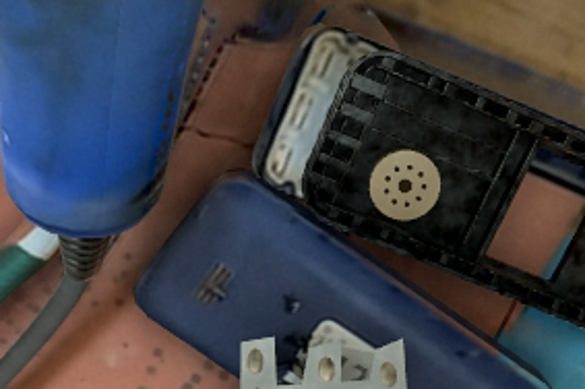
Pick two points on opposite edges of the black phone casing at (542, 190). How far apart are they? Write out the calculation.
Actual span ≈ 4.2 cm
Edge pixels: (497, 293), (570, 128)
Span in the image = √((570 - 497)² + (293 - 128)²) = 180 px
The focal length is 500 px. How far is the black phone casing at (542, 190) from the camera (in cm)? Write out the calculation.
Distance from the camera = focal length × actual span / span in the image = 500 × 4.2 / 180 = 11.7 cm
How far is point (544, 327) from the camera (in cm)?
14.2
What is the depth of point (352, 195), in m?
0.124
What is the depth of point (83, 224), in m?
0.082
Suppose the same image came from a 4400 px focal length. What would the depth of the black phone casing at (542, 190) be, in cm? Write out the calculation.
Distance from the camera = focal length × actual span / span in the image = 4400 × 4.2 / 180 = 102.7 cm
